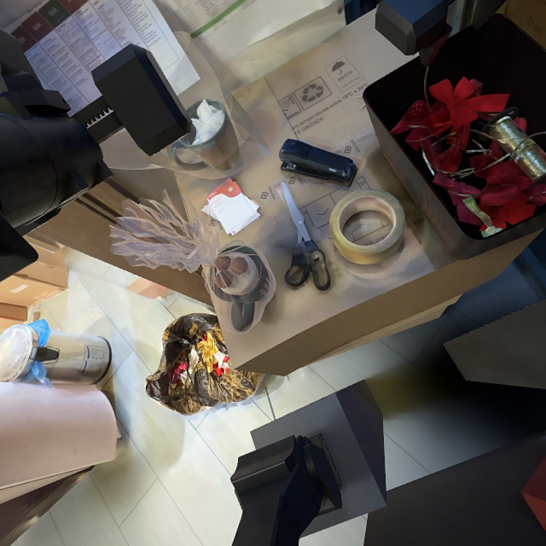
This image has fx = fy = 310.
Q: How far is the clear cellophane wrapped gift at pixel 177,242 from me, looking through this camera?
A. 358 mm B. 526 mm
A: A.
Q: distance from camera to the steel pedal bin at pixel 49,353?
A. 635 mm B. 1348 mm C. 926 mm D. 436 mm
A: B.
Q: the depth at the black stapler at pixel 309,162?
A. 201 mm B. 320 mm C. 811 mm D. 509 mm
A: D.
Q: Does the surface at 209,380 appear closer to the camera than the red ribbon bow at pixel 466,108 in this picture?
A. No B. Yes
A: A.
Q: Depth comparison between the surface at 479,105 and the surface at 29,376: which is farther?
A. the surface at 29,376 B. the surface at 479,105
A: A.
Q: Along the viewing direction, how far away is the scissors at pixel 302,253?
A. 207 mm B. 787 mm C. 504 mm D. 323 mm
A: C.
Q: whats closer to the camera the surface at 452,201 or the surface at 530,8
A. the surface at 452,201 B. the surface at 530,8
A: A.
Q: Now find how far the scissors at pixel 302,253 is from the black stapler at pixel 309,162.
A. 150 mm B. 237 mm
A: A.
